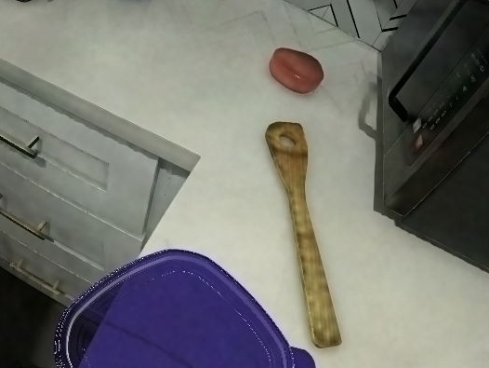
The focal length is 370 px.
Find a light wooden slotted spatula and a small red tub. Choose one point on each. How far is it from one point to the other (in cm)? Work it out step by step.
Light wooden slotted spatula: at (286, 163), depth ≈ 43.7 cm
Small red tub: at (285, 71), depth ≈ 54.6 cm
Difference in the image plane ≈ 15.1 cm
Depth difference = 54.6 - 43.7 = 10.9 cm
Straight-line distance = √(difference in the image plane² + depth difference²) = √(15.1² + 10.9²) = 18.6 cm
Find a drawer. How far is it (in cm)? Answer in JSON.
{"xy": [92, 257], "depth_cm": 65.0}
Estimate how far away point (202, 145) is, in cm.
40.6
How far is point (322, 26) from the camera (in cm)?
83.4
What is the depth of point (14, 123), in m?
0.45
